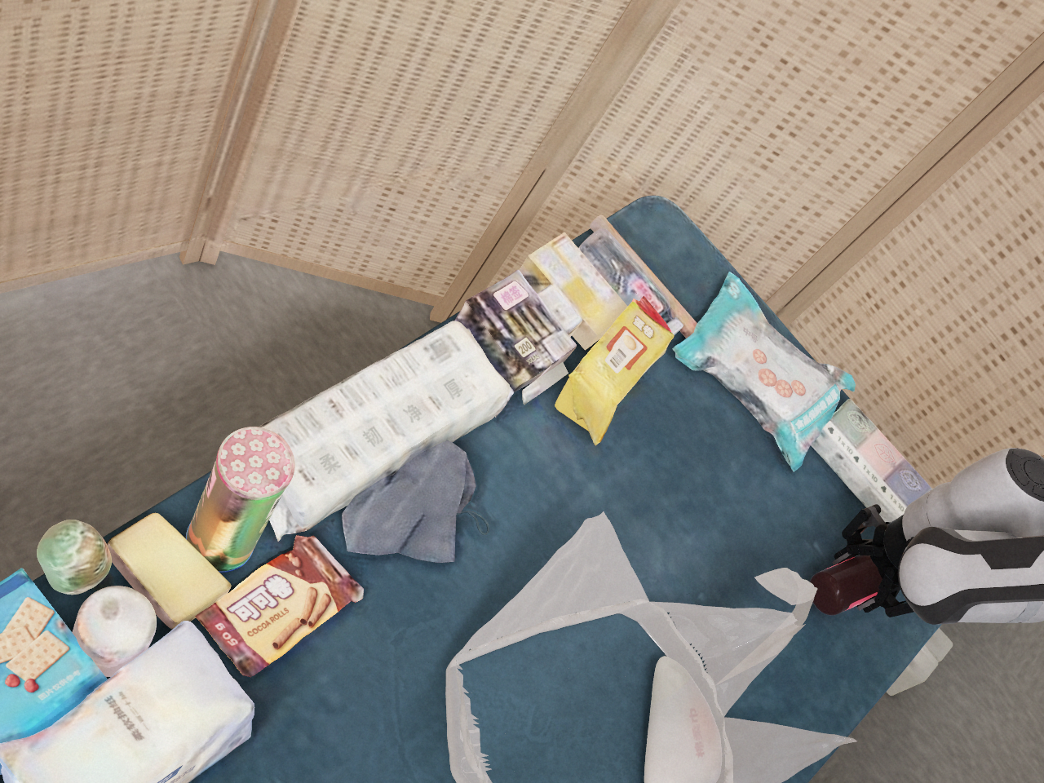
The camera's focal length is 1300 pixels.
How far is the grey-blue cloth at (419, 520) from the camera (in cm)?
148.9
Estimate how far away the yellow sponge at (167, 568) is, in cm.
134.7
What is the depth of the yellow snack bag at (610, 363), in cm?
157.4
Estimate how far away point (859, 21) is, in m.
1.80
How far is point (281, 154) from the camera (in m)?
2.19
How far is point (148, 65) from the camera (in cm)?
188.3
